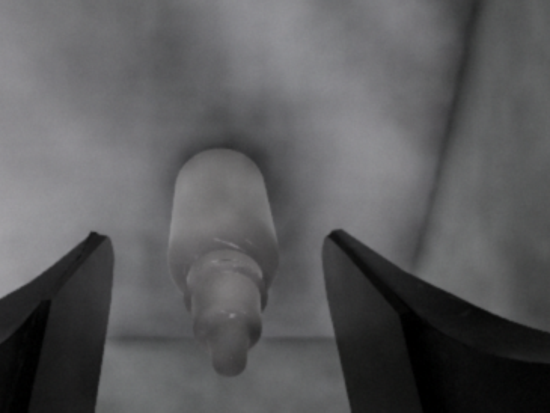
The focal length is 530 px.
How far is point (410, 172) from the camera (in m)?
0.183
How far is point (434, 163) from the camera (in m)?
0.181
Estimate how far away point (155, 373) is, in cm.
19.8
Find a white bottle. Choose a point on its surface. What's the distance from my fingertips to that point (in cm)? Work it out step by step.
Where the fingertips would meet: pixel (215, 228), depth ≈ 14.7 cm
White bottle: pixel (210, 183), depth ≈ 15.4 cm
Ahead = object depth - fingertip depth = 15.4 - 14.7 = 0.7 cm
Right of the fingertips ≈ -0.1 cm
Down from the fingertips ≈ -1.3 cm
Straight-line distance = √(ahead² + right² + down²) = √(0.7² + (-0.1)² + (-1.3)²) = 1.5 cm
